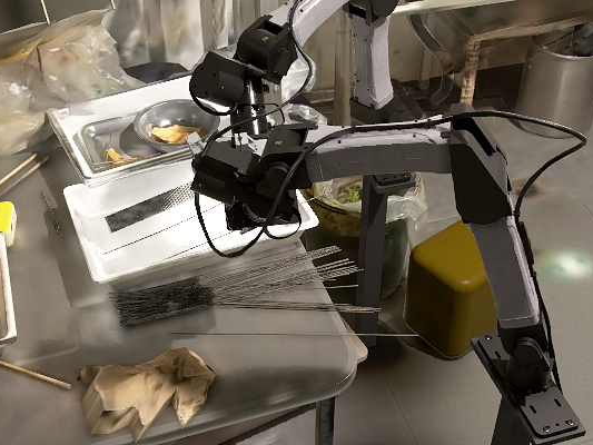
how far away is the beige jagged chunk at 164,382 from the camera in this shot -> 1.3 m
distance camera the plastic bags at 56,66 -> 1.7 m
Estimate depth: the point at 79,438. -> 1.2 m
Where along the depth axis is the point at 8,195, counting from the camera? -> 1.7 m
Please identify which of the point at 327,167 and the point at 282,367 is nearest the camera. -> the point at 327,167
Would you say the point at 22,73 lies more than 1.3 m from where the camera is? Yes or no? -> yes
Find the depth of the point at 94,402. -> 1.2 m
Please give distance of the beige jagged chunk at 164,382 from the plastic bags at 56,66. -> 0.8 m
